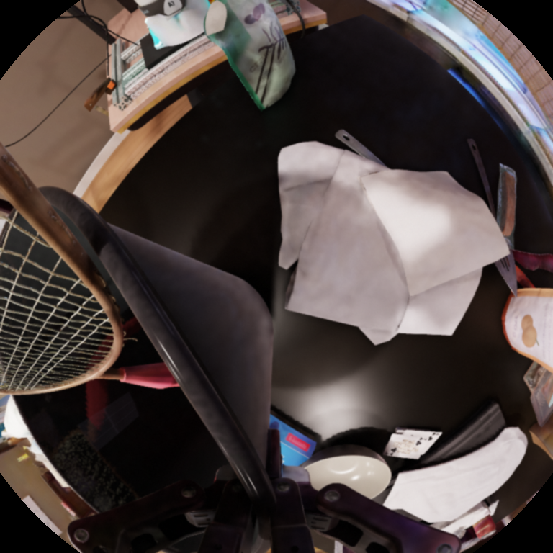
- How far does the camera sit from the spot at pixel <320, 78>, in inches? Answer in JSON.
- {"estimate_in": 11.7}
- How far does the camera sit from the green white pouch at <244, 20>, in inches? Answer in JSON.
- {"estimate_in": 6.4}
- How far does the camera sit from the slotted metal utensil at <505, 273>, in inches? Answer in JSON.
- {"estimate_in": 9.3}
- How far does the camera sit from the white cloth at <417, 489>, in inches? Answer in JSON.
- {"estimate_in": 10.0}
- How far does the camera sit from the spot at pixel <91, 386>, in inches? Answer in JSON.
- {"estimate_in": 7.7}
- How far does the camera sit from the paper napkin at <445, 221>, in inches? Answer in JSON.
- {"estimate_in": 9.2}
